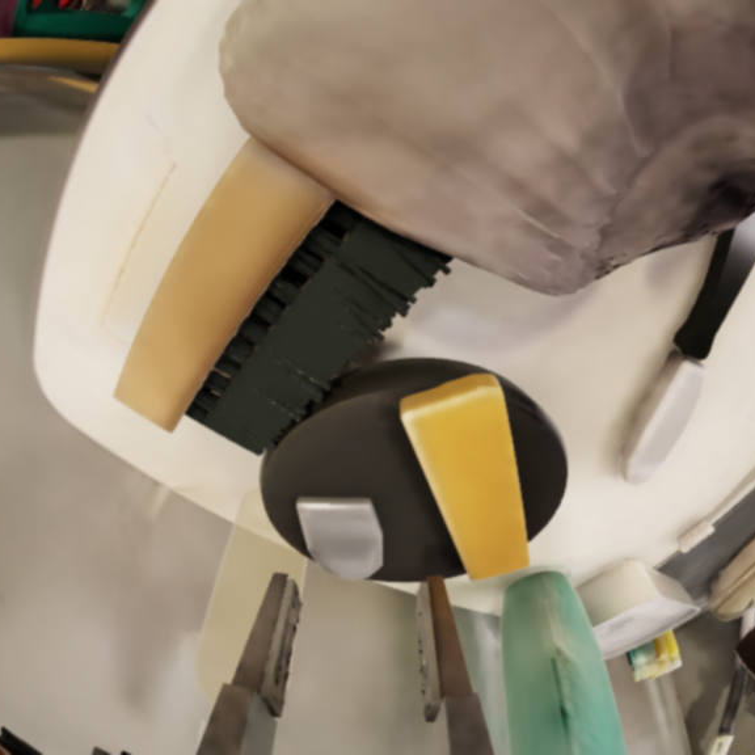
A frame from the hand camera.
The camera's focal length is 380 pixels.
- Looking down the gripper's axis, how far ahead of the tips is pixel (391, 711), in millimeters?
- 8mm or so.
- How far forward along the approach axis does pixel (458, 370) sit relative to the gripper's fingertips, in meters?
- That'd be 0.015m.
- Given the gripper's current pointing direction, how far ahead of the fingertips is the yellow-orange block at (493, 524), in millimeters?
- 12mm from the fingertips.
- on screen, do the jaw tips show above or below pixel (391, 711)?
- The jaw tips appear above pixel (391, 711) in the image.
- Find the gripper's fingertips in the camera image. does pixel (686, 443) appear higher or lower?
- Pixel (686, 443) is higher in the camera image.
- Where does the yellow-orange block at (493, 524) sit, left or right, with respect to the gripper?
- It's right for the yellow-orange block at (493, 524).
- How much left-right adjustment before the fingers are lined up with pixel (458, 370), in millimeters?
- Roughly 25mm right.
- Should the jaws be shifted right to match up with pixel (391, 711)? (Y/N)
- Y
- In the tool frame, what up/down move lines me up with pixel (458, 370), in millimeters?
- Move 65mm up.
